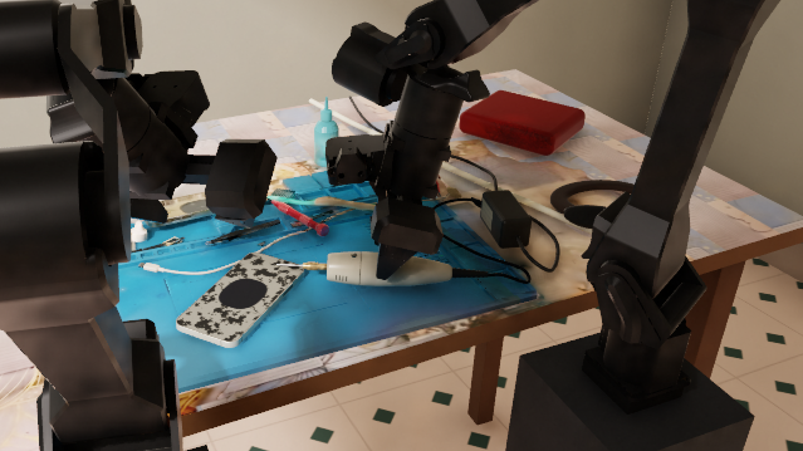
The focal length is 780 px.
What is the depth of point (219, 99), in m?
2.26
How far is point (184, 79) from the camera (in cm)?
64.0
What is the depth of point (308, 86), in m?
2.35
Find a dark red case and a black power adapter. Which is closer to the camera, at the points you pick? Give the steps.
Dark red case: at (529, 117), depth ≈ 113.6 cm
Black power adapter: at (504, 220), depth ≈ 87.4 cm
Comparison: 87.4 < 113.6
Closer to the camera: black power adapter
